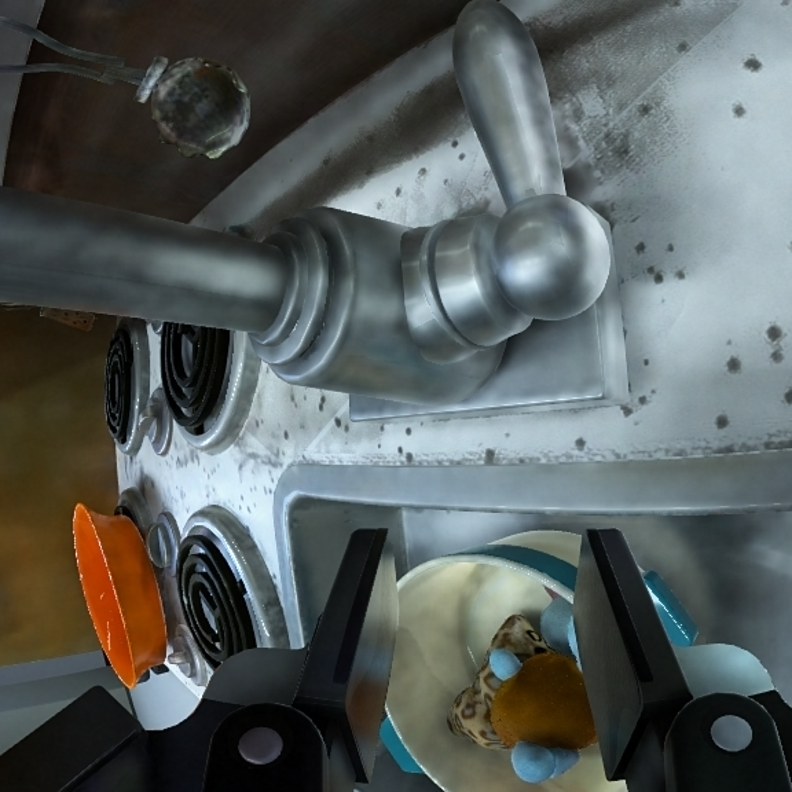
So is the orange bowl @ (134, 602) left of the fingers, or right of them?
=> left
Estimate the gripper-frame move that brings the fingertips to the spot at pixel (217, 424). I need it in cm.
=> left by 13.9; down by 3.5; forward by 15.5
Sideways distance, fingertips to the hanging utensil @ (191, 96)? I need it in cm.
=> left by 9.4
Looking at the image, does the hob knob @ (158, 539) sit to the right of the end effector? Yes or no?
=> No.
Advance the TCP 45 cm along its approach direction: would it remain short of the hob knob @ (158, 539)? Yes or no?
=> No.
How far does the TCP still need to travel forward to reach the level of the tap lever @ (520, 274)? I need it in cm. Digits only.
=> 1.9
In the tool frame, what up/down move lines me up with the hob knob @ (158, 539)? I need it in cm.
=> down by 14.4
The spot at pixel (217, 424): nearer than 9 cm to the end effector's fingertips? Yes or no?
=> No.
